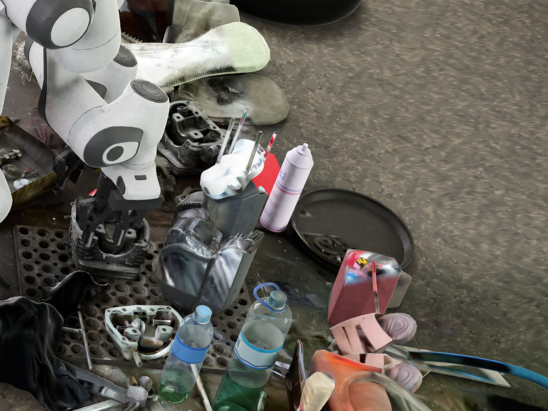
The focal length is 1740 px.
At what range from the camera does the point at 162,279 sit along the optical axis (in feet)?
10.70

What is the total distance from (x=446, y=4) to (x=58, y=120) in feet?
6.33

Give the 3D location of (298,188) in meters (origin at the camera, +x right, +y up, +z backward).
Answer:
(0.049, 0.035, -3.551)

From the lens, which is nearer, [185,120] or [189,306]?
[189,306]

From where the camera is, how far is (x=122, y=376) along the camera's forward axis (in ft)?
10.35

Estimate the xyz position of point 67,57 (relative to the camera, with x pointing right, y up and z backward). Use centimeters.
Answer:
(-31.9, 22.9, -269.1)

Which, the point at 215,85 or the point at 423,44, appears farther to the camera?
the point at 423,44

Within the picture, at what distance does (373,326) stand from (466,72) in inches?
51.38

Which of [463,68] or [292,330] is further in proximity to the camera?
[463,68]

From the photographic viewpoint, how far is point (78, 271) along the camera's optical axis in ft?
10.59

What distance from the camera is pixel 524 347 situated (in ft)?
11.72

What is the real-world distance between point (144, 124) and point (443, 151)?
1.30 m

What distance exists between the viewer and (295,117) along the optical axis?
3975 millimetres

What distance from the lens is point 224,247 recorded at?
3170mm

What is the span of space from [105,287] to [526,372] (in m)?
0.84

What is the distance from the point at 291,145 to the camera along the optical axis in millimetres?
3882

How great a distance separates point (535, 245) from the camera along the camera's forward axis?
3868 millimetres
